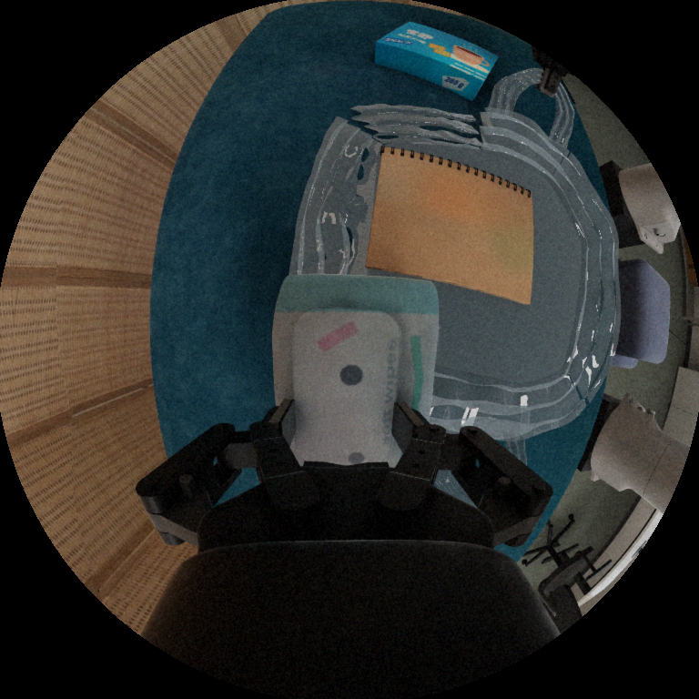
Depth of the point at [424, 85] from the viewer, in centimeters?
18.8 cm, roughly.

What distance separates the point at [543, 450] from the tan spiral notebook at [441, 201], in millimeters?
The distance is about 360 mm.

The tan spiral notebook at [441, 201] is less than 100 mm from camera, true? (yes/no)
no

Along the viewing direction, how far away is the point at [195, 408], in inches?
It's about 10.5 in away.

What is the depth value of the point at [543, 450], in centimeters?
It's 25.8 cm away.

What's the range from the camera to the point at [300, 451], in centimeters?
I'd say 15.2 cm.

